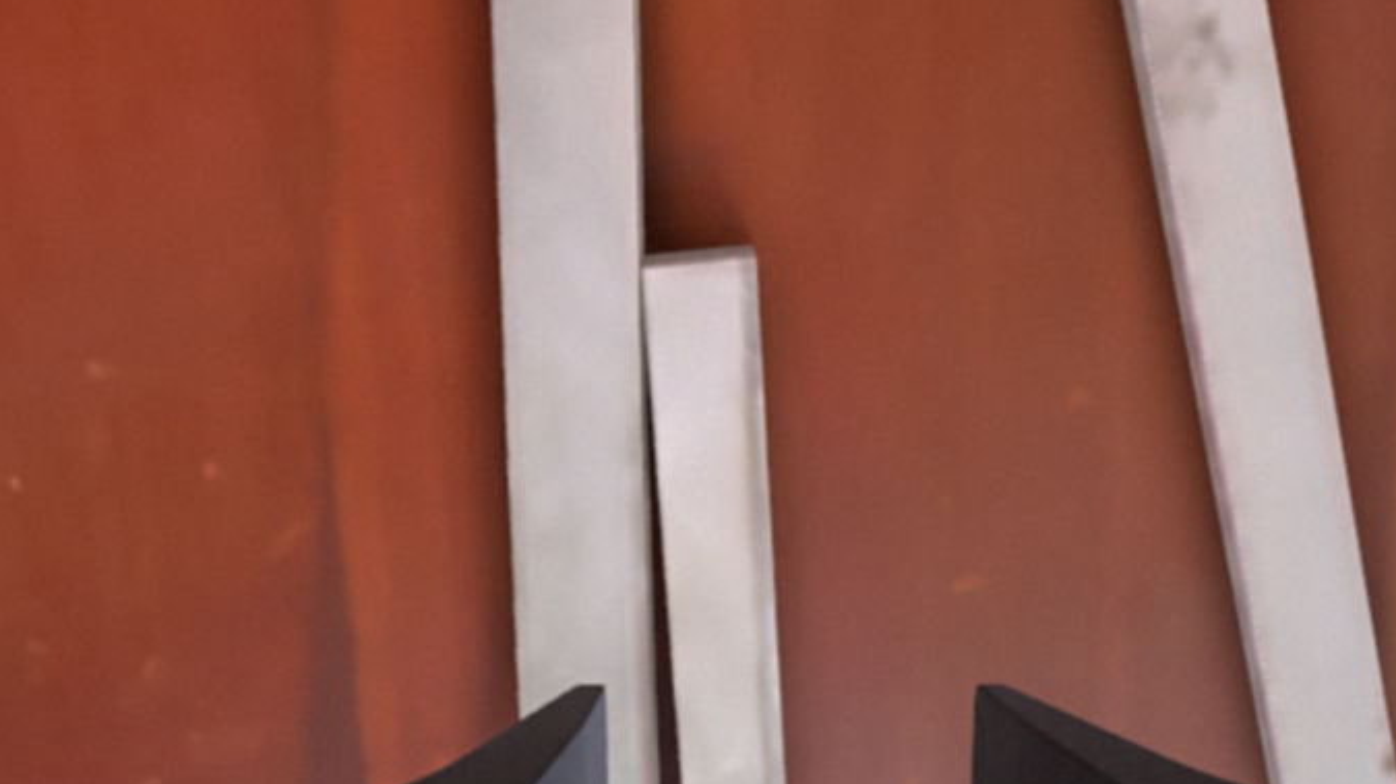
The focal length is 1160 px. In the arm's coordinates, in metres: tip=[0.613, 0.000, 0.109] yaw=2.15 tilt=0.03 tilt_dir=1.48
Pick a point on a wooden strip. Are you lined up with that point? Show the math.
Wooden strip: pixel (551, 40)
Spot straight below the gripper: (767, 566)
Offset right in the picture ~ -0.026 m
Offset up in the picture ~ 0.066 m
Picture right, in the arm's axes = (cos(yaw), sin(yaw)) = (cos(2.15), sin(2.15)) = (-0.547, 0.837)
Picture up, in the arm's axes = (-sin(yaw), cos(yaw)) = (-0.837, -0.547)
Move = offset right * picture right + offset up * picture up = -0.026 * (-0.547, 0.837) + 0.066 * (-0.837, -0.547) = (-0.041, -0.058) m
New position = tip + move = (0.613, 0.000) + (-0.041, -0.058) = (0.572, -0.058) m
Length of the move = sqrt((-0.041)**2 + (-0.058)**2) = 0.071 m
Lined up (within 0.02 m)? 0.071 >= 0.02, so no
